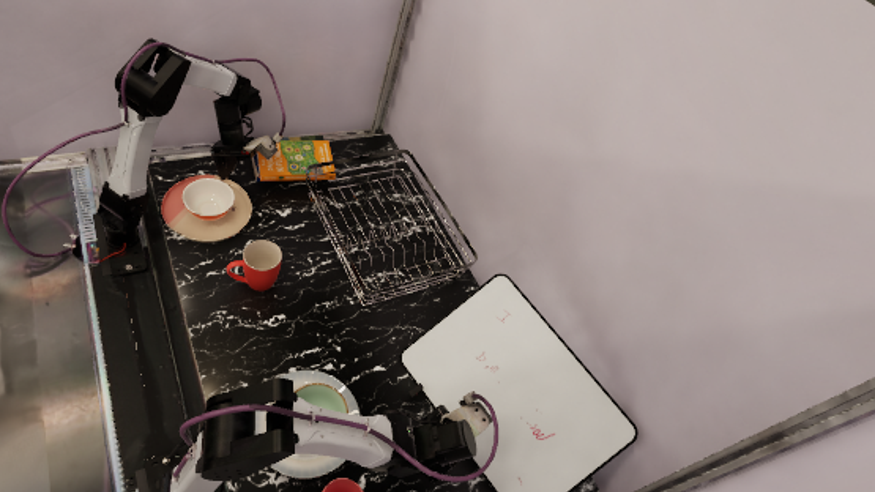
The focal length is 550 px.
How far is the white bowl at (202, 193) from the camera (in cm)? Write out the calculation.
Real size ≈ 11.7 cm
Edge pixels: (183, 199), (234, 199)
Size in pixels = 234 - 183 = 51 px
Depth = focal length × real size / size in pixels = 550 × 11.7 / 51 = 126.2 cm
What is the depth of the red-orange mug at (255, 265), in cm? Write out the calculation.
Real size ≈ 10.7 cm
Edge pixels: (246, 283), (268, 241)
Size in pixels = √((268 - 246)² + (283 - 241)²) = 47 px
Depth = focal length × real size / size in pixels = 550 × 10.7 / 47 = 125.2 cm
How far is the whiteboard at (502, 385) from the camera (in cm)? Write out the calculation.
Real size ≈ 42.3 cm
Edge pixels: (443, 315), (584, 482)
Size in pixels = √((584 - 443)² + (482 - 315)²) = 219 px
Depth = focal length × real size / size in pixels = 550 × 42.3 / 219 = 106.2 cm
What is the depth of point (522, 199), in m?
1.229
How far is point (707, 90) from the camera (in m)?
0.807
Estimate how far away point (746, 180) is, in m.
0.783
